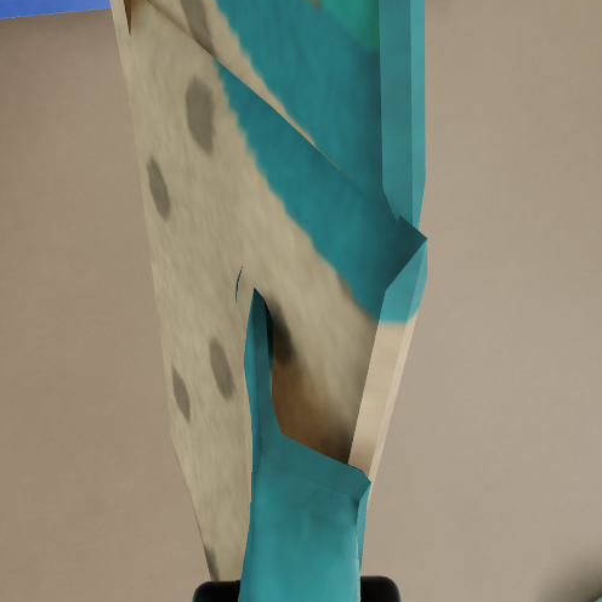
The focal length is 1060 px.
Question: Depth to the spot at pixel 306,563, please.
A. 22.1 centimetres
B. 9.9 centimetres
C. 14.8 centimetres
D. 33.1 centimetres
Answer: B

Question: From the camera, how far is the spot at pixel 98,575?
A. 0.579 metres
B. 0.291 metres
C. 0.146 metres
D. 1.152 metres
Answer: A

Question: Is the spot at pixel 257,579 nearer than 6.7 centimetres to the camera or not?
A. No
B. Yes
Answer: A

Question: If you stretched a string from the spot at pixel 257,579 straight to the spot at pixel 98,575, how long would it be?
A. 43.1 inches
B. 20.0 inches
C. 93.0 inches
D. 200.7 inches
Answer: B

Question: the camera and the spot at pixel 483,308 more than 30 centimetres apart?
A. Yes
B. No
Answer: A

